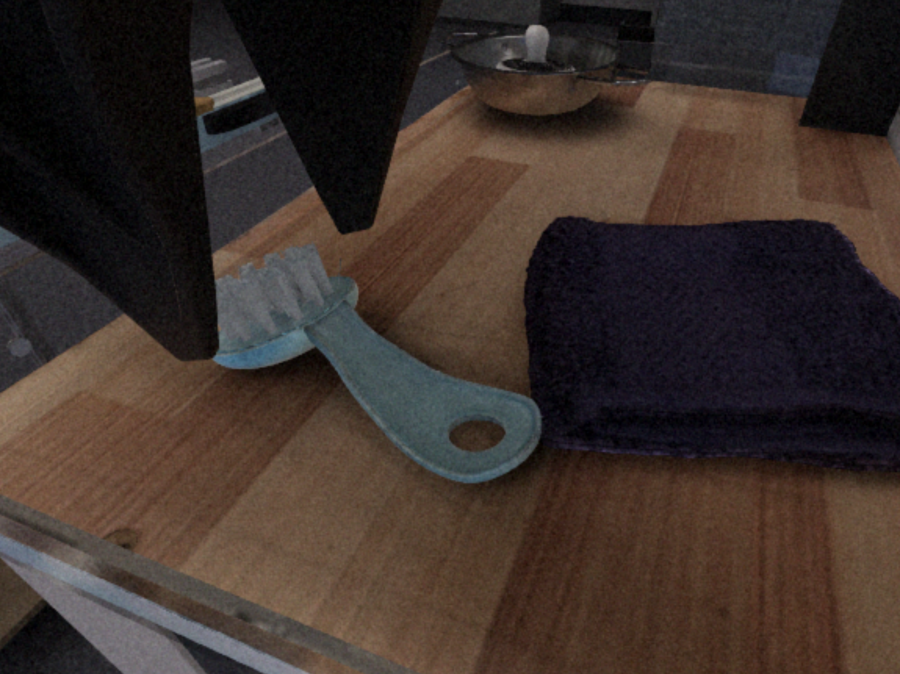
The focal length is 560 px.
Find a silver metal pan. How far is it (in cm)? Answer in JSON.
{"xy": [567, 86], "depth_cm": 29.5}
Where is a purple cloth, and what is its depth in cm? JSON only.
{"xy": [784, 349], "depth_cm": 14.9}
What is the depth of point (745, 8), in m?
0.36
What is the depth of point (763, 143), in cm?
29.8
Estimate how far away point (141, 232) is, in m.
0.10
